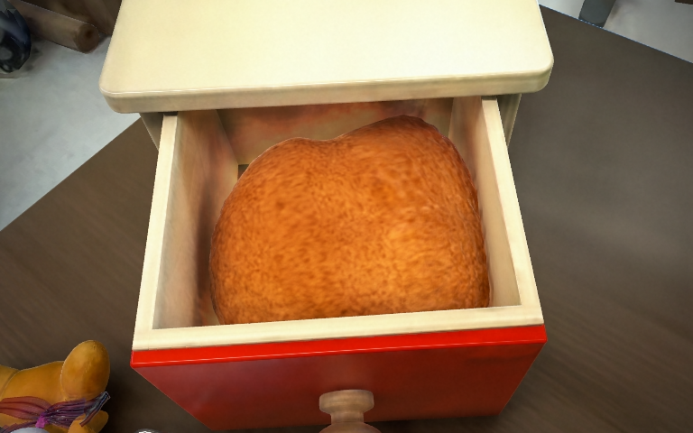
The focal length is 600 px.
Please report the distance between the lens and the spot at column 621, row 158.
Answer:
301 mm.
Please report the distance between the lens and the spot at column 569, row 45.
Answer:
349 mm.
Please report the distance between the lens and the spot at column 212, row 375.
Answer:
172 mm.
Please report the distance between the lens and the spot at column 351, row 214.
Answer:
198 mm.
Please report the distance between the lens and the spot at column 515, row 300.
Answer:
169 mm.
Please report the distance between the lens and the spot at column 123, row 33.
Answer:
208 mm.
